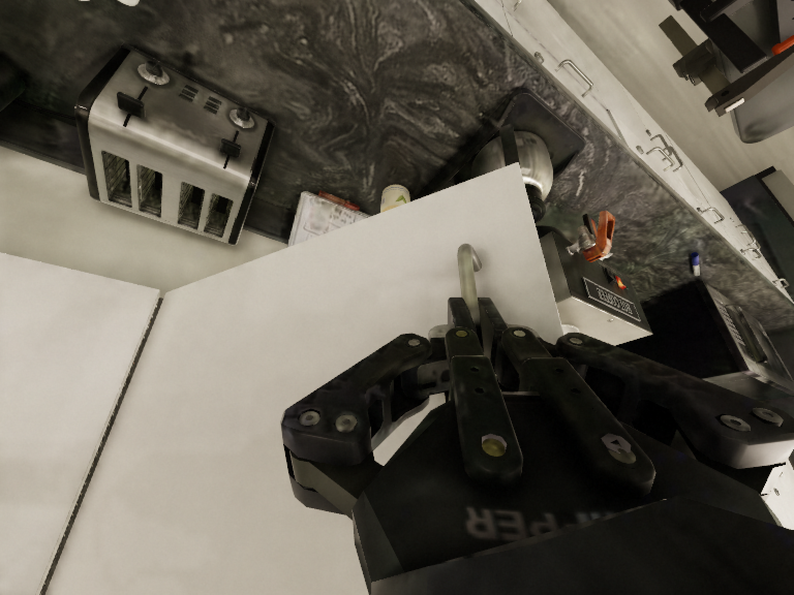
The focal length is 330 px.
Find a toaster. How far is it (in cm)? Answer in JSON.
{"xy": [151, 131], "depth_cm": 51.9}
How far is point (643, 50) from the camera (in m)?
1.328
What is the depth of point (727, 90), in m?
0.423
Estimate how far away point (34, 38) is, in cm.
55.1
